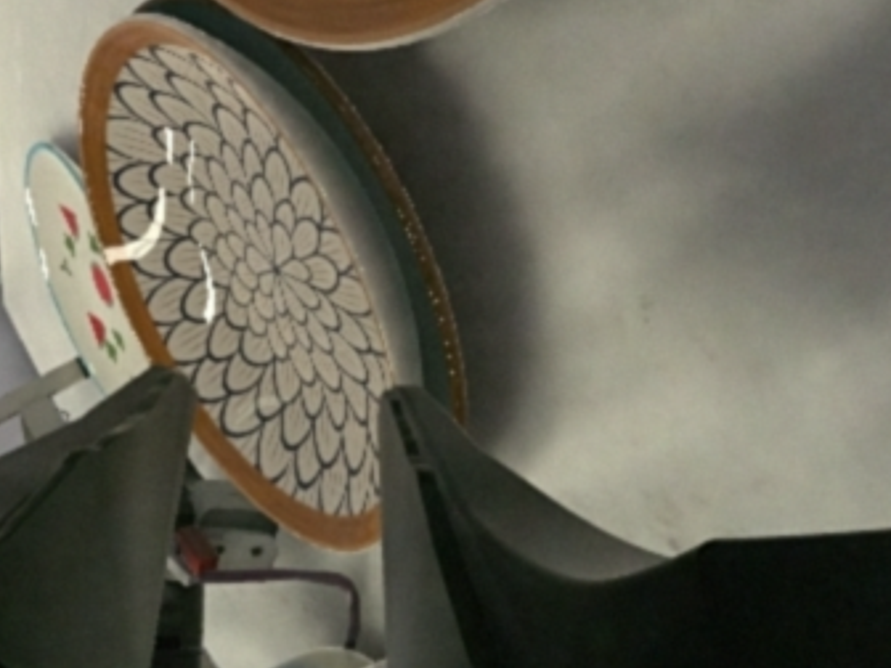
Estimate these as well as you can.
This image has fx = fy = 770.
Follow the gripper's pointing line: does it get within 3 centimeters of the petal plate at (216, 139)?
Answer:
No.
Say whether the arm needs to shift left or right to align with the point at (672, 459).
Answer:
Right.
How far into the scene is the petal plate at (216, 139), counting from the camera (cm)? Round it.
Answer:
28 centimeters.
From the jaws, how far left or right is the point at (653, 353) (cm)? Round it.
Answer:
Right by 9 centimeters.
